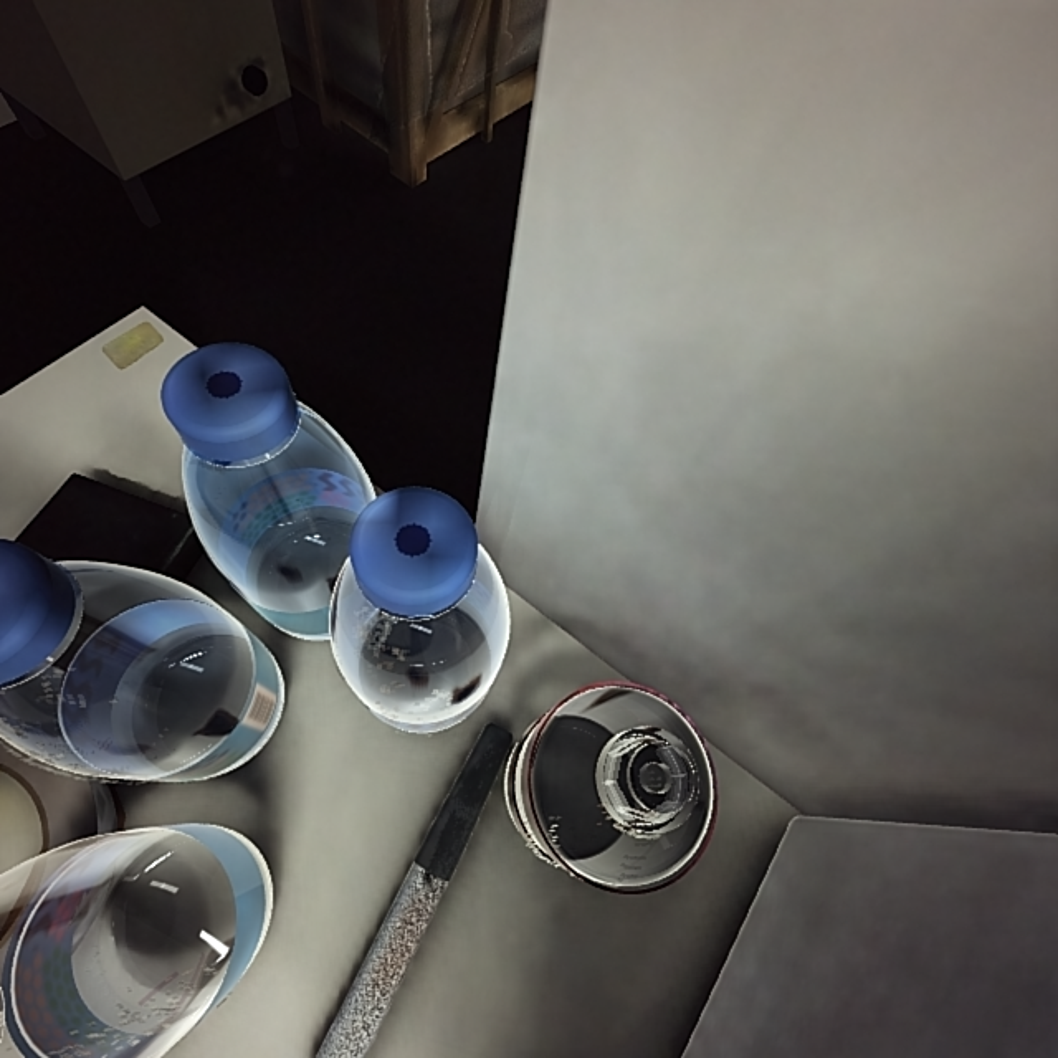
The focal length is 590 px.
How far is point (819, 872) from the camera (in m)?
0.22
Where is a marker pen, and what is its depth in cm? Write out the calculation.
Pixel: (366, 1009)
Edge pixels: (365, 959), (403, 978)
Apparent span = √((403 - 365)² + (978 - 959)²) = 42 px
Actual span ≈ 1.6 cm
Distance from the camera = focal length · actual span / apparent span = 590 · 1.6 / 42 = 22.5 cm
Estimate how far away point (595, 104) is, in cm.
10.1
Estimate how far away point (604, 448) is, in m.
0.17
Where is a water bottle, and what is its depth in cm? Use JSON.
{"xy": [139, 685], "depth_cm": 15.7}
